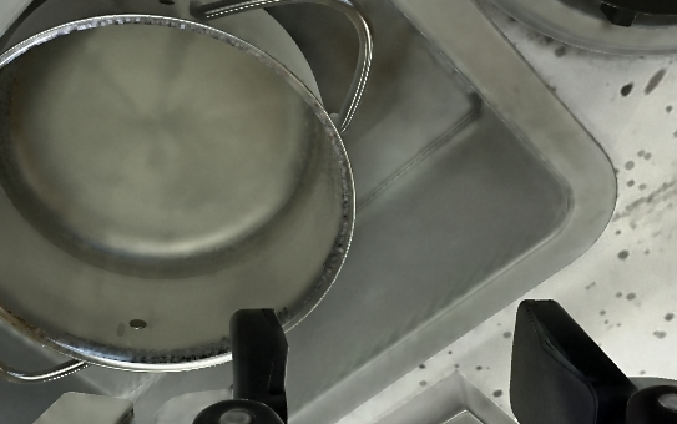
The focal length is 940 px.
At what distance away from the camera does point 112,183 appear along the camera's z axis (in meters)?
0.350

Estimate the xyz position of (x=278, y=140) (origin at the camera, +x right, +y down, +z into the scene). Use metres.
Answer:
(-0.022, -0.026, 0.347)

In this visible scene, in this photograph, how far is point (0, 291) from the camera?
0.999ft

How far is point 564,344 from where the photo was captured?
148mm

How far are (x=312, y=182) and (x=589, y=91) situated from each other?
0.110 m

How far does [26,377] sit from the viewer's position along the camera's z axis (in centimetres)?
32.4

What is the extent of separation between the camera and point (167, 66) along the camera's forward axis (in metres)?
0.327

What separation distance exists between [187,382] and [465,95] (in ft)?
0.526

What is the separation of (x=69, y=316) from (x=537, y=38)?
0.181m

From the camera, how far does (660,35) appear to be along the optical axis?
253mm

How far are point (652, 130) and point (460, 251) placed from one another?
0.071 metres

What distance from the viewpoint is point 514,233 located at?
1.004ft

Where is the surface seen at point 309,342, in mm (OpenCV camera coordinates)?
(-11, 48, 344)

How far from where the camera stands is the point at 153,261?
36.4 centimetres
